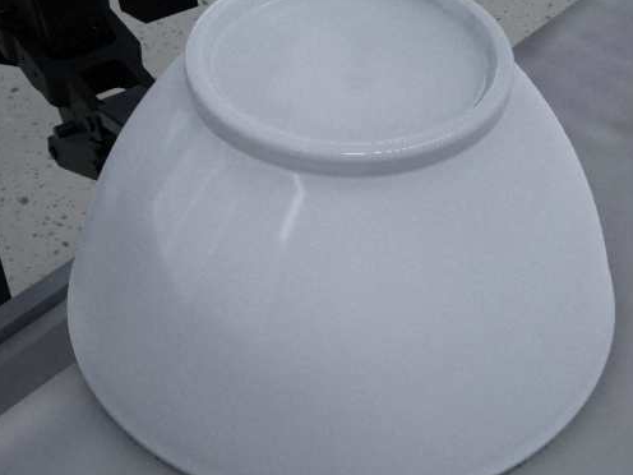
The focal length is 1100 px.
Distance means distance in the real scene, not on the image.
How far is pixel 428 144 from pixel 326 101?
2.5 centimetres

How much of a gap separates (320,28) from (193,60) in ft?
0.100

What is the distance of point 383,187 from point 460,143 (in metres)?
0.016

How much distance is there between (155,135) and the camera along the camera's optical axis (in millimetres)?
218

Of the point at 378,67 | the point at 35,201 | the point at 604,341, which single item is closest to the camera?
the point at 378,67

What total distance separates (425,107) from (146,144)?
2.20 inches

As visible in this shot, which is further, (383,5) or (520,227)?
(383,5)

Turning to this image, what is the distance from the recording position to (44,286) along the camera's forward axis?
2.508 feet

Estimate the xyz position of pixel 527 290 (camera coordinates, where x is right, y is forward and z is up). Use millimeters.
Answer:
(41, 210, -10)

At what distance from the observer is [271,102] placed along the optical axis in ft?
0.689

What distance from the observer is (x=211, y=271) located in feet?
0.671

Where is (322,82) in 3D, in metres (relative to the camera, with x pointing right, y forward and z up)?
(0.001, 0.215, 0.030)

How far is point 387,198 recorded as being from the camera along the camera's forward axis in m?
0.197

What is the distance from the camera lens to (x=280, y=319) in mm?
201

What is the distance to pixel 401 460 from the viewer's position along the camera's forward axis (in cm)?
21.1

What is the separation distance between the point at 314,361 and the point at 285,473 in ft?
0.084

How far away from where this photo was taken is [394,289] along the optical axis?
0.199m

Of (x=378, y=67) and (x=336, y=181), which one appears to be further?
(x=378, y=67)

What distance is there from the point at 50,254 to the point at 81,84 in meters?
1.160

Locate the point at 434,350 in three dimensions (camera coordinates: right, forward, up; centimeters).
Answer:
(2.2, 20.3, -2.1)

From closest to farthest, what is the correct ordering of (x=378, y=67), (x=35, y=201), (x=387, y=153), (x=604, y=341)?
(x=387, y=153), (x=378, y=67), (x=604, y=341), (x=35, y=201)

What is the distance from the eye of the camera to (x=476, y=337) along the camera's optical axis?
0.206 m

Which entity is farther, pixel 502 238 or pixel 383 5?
pixel 383 5
